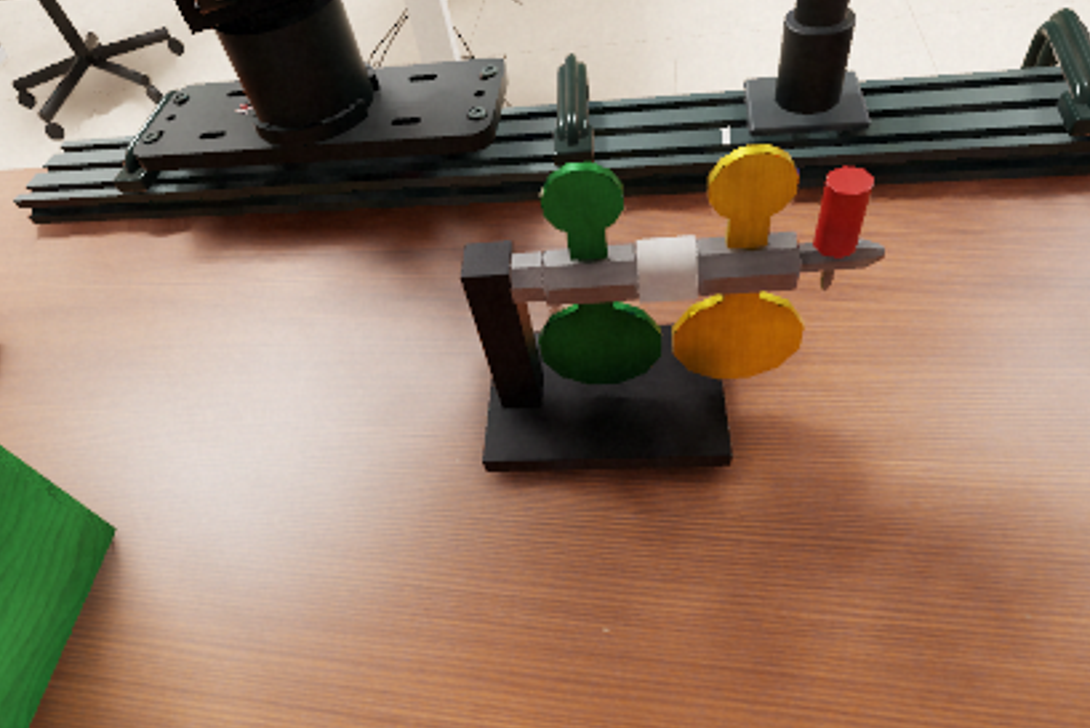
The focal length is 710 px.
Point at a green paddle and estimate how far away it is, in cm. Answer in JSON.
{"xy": [568, 193], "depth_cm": 20.4}
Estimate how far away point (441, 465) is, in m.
0.28
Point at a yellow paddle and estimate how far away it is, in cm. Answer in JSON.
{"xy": [710, 334], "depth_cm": 24.8}
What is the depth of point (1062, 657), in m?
0.20
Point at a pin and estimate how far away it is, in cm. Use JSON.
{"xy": [846, 190], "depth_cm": 19.5}
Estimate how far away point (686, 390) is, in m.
0.27
